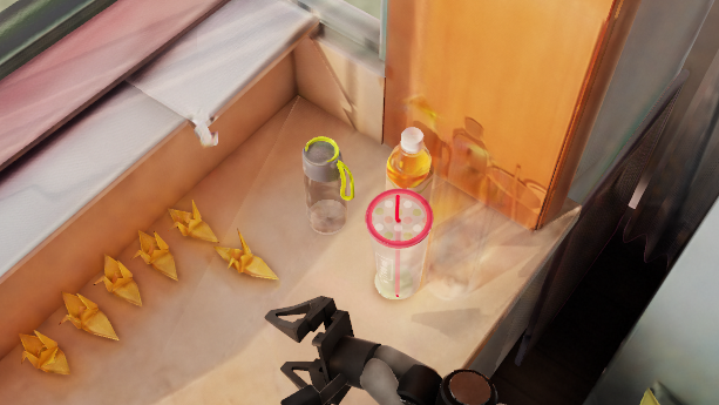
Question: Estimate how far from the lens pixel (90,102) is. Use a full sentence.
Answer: Pixel (90,102) lies at roughly 1146 millimeters from the camera.

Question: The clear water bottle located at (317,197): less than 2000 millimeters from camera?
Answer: yes

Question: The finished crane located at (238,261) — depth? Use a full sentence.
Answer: The distance from the camera to the finished crane located at (238,261) is 1178 millimeters.

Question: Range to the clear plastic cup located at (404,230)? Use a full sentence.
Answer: The z-distance from the camera to the clear plastic cup located at (404,230) is 1013 millimeters.

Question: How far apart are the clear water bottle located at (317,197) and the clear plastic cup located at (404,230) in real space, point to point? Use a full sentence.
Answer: The actual distance between the clear water bottle located at (317,197) and the clear plastic cup located at (404,230) is close to 178 millimeters.

